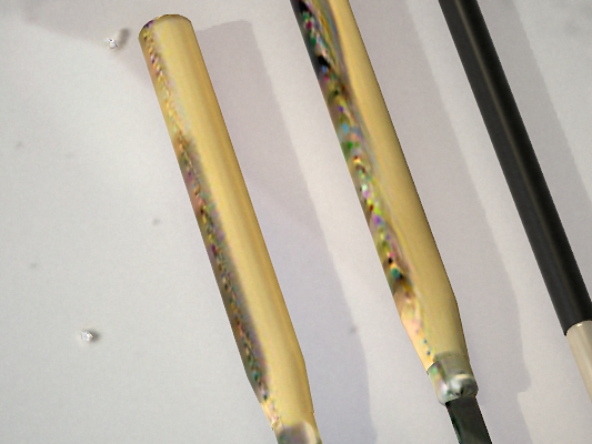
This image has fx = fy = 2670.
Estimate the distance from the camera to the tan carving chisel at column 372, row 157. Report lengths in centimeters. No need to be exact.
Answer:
It's 57 cm away.
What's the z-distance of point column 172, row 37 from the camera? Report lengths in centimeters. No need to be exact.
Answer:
Point column 172, row 37 sits about 59 cm away.
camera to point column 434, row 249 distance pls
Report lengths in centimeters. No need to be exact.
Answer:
It's 57 cm away.
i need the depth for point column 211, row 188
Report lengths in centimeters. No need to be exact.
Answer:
About 57 cm from the camera.
